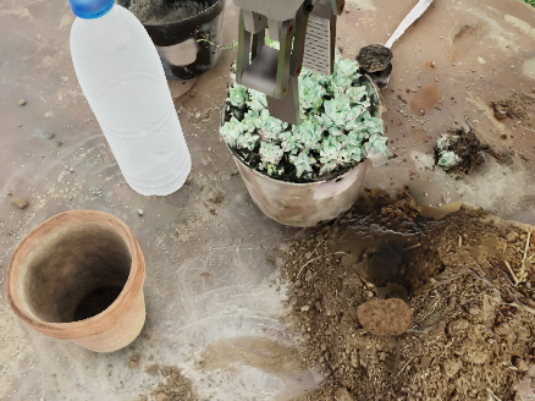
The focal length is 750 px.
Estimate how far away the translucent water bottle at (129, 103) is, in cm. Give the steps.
Real size ≈ 6.6 cm
Opposite edges: (95, 115), (169, 90)
Apparent size = sqrt((169 - 95)^2 + (115 - 90)^2) = 78 px
Distance from the camera = focal length * real size / apparent size = 750 * 6.6 / 78 = 63.5 cm
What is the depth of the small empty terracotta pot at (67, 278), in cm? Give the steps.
Real size ≈ 11.0 cm
Opposite edges: (6, 280), (143, 280)
Apparent size = 143 - 6 = 137 px
Distance from the camera = focal length * real size / apparent size = 750 * 11.0 / 137 = 60.2 cm
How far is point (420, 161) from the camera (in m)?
0.742
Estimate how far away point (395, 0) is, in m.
0.874
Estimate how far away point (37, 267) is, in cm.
63.1
